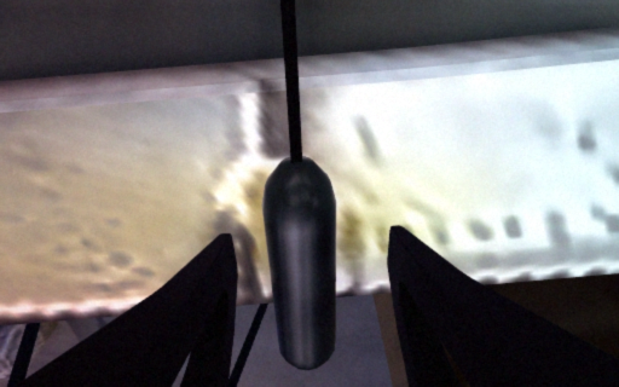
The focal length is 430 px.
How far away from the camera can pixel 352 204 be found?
0.115 metres

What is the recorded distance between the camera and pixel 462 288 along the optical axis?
0.243 feet

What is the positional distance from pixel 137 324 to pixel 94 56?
7.6 centimetres

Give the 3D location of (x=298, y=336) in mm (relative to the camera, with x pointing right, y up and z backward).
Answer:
(-3, -40, -119)

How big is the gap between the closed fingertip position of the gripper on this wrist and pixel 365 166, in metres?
0.027

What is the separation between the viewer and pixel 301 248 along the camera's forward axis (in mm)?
99

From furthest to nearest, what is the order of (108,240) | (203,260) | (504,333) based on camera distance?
(108,240)
(203,260)
(504,333)

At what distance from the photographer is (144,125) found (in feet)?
0.328

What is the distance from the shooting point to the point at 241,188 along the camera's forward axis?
0.364ft

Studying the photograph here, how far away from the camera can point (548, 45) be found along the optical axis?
101 mm

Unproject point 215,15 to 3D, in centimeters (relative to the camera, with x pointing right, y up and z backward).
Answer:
(-2.3, 4.4, -10.5)

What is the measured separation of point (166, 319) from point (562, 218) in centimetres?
10.9

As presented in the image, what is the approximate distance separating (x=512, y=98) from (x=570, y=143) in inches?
0.85

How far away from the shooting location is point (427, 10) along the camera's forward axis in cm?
10.6

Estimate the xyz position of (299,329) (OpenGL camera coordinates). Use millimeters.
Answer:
(-3, -37, -117)

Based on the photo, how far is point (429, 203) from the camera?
4.55 inches

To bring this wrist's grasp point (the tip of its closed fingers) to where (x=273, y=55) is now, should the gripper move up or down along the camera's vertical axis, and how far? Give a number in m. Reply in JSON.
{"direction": "up", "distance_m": 0.051}

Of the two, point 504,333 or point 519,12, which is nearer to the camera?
point 504,333

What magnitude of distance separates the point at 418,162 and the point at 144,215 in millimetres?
74

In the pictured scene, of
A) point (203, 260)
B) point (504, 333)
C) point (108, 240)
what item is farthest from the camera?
point (108, 240)

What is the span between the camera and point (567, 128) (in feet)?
0.342

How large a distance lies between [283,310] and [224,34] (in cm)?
7.3

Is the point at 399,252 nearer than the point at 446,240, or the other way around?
the point at 399,252

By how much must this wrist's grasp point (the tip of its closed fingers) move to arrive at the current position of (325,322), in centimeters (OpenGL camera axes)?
(0.4, -2.1, -0.3)

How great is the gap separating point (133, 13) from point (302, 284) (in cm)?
7.9

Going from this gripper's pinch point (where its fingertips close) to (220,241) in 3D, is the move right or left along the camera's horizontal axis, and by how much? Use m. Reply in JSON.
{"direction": "left", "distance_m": 0.022}
